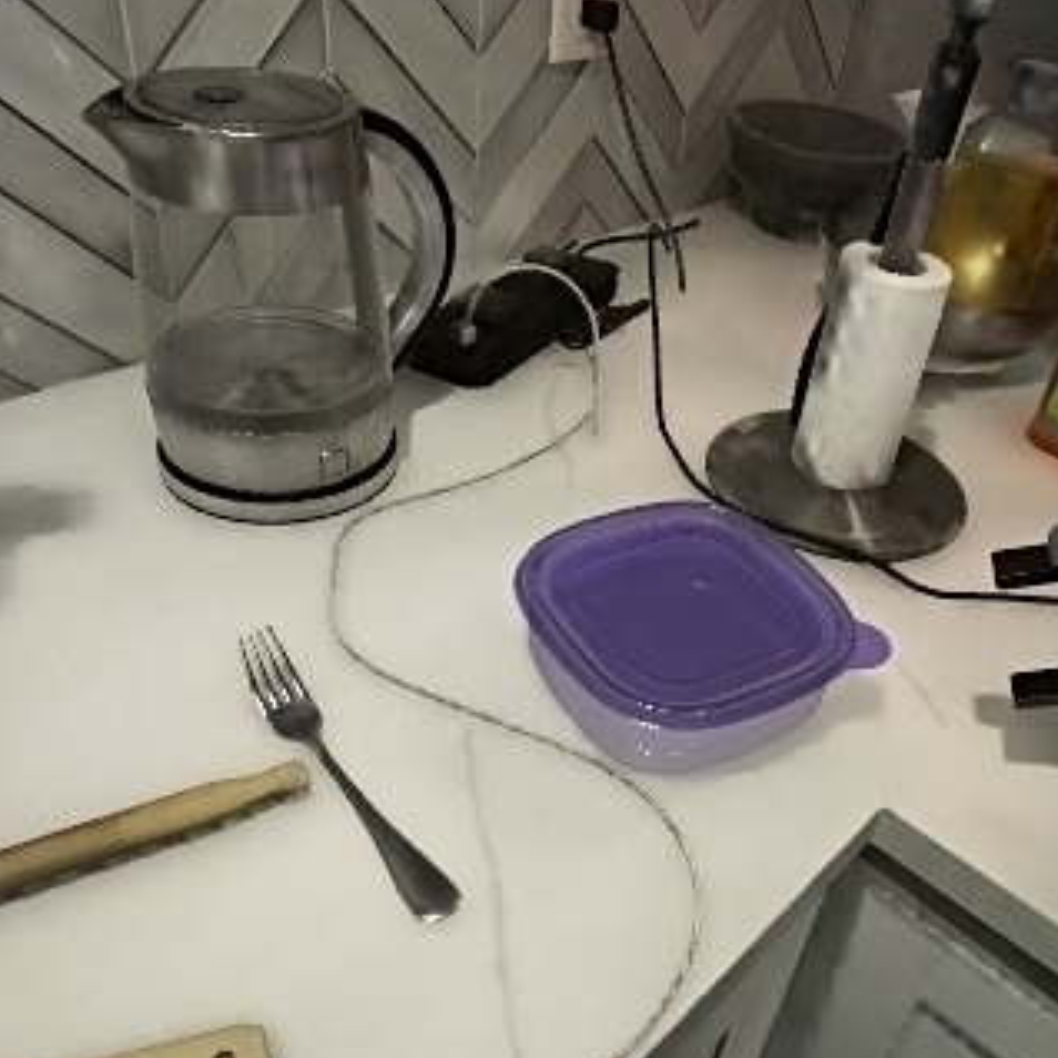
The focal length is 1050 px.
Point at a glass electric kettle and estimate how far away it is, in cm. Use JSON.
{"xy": [291, 244], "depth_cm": 57.3}
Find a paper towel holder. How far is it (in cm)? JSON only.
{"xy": [850, 434], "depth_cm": 72.9}
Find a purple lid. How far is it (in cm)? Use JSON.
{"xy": [637, 633], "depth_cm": 55.6}
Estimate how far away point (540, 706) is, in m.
0.575
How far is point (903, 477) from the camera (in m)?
0.786
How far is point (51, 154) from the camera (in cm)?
67.9
